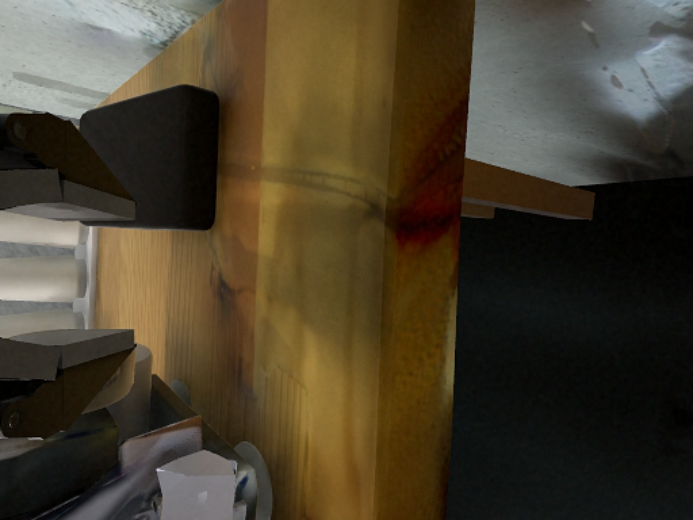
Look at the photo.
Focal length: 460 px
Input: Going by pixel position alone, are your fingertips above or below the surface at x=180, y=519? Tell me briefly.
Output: The fingertips appear above the surface at x=180, y=519 in the shot.
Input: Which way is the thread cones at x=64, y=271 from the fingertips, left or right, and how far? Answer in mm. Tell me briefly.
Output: My estimate is 225 millimeters left.
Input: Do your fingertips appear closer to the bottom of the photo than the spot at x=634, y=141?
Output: Yes.
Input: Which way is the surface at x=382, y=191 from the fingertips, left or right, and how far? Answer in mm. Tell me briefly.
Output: My estimate is 97 millimeters right.
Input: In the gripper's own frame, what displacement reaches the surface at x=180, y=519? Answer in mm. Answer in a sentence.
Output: Move the gripper 25 millimeters right, 88 millimeters down and 13 millimeters forward.
